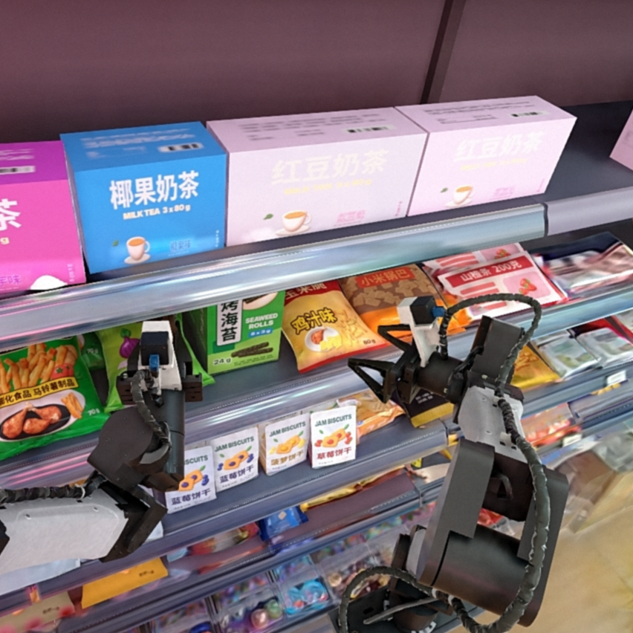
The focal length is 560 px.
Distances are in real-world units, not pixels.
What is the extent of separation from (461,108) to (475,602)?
0.674 m

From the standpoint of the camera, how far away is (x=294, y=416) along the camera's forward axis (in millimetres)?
1169

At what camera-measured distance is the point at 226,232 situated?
0.722 meters

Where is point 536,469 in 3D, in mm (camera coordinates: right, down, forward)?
(174, 120, 451)

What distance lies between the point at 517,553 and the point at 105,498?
0.396m

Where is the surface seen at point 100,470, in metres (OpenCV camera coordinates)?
(-0.212, 0.151, 0.548)

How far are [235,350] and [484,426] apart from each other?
18.53 inches

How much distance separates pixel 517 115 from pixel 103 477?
29.98 inches

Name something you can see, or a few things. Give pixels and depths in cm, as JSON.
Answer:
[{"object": "blue box", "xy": [115, 174], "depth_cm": 59.5}, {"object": "plastic packet", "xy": [596, 264], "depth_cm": 128.3}, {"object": "pink box", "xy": [462, 133], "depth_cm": 78.9}]

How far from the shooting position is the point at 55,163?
1.893ft

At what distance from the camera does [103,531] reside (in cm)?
55.3

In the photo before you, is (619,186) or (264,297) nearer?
(264,297)

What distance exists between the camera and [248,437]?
1095 mm

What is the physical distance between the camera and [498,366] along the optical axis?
0.727m

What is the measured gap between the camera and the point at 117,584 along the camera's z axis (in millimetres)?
1212

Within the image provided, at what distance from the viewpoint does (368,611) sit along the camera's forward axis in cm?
78.3

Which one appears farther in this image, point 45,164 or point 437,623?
point 437,623

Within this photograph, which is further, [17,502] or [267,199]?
[267,199]
